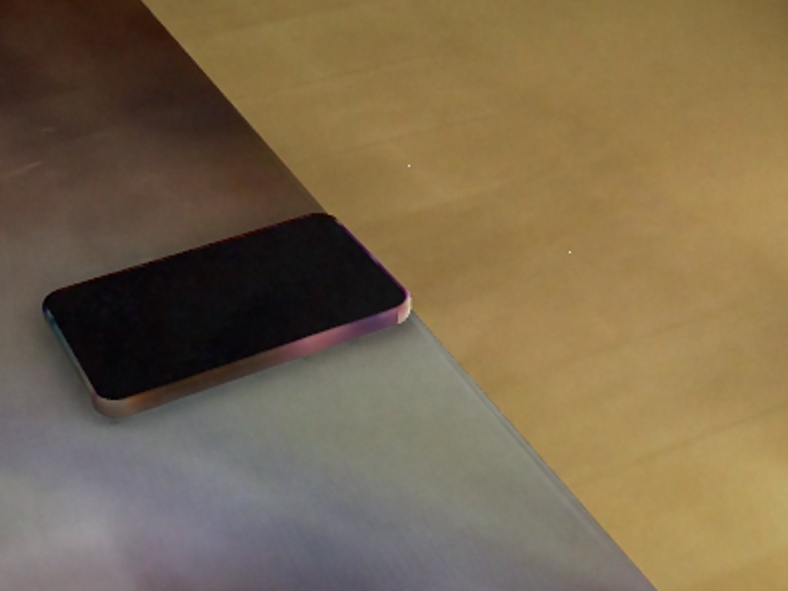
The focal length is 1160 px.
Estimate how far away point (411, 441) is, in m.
0.487
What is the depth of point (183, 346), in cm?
52.0
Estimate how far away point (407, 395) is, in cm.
50.9
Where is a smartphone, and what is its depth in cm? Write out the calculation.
Position in the image: (173, 322)
Edge pixels: (66, 361), (375, 258)
Size in the image = sqrt((375 - 66)^2 + (361 - 258)^2) = 326 px
Real size: about 15.8 cm
Depth = focal length * real size / size in the image = 1160 * 15.8 / 326 = 56.2 cm
